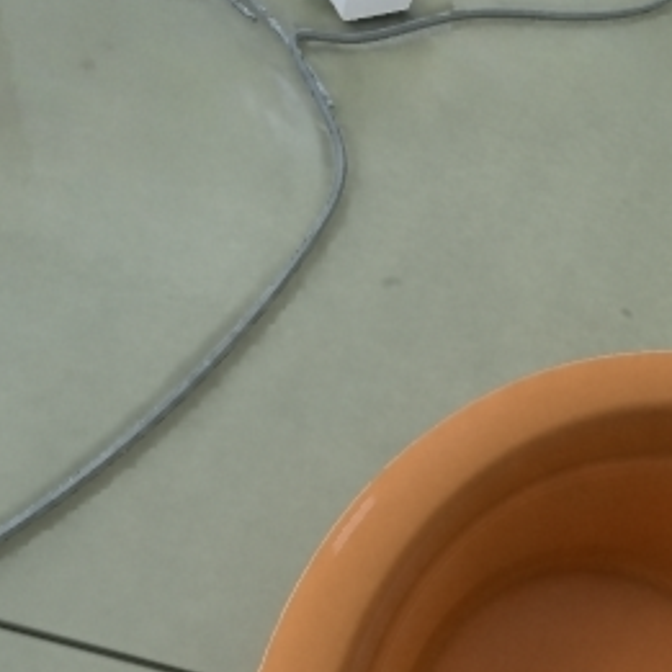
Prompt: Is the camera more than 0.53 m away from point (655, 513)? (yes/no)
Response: No.

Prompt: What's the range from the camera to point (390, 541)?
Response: About 0.178 m.

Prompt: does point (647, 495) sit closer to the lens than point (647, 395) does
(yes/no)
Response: No.

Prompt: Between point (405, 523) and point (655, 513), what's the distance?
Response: About 0.136 m.

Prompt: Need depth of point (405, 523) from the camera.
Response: About 0.180 m.

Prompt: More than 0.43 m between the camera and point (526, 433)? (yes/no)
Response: No.

